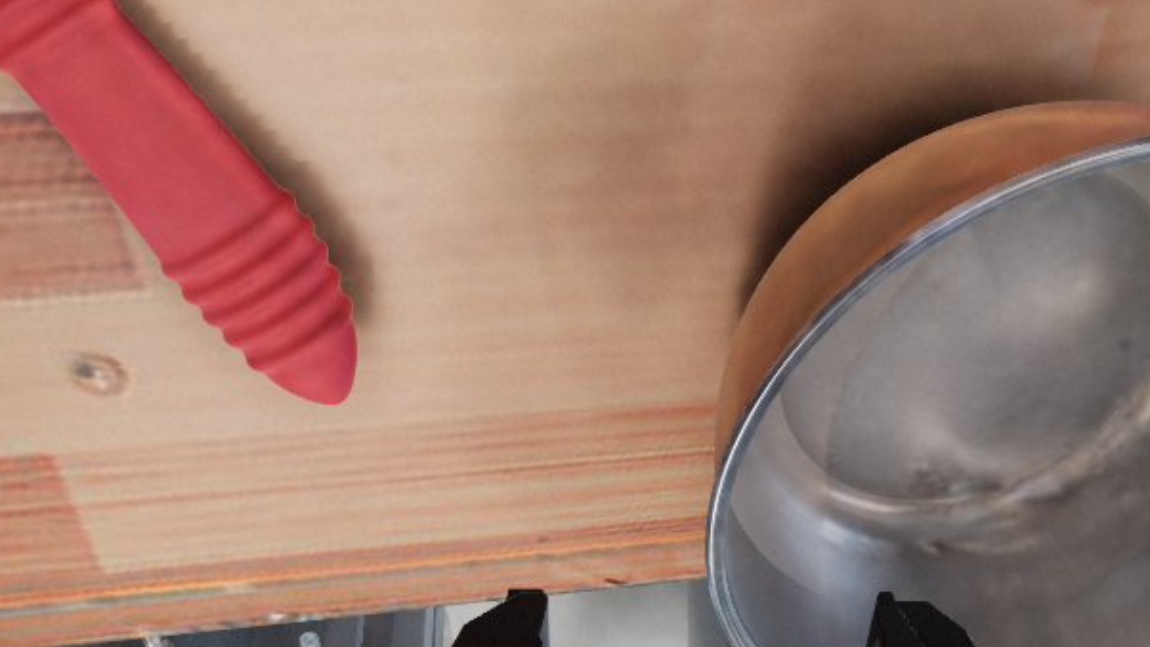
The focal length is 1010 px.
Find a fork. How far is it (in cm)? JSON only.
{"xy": [102, 67], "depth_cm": 13.6}
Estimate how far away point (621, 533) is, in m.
0.21
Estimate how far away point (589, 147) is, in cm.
15.9
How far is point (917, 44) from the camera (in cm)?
15.6
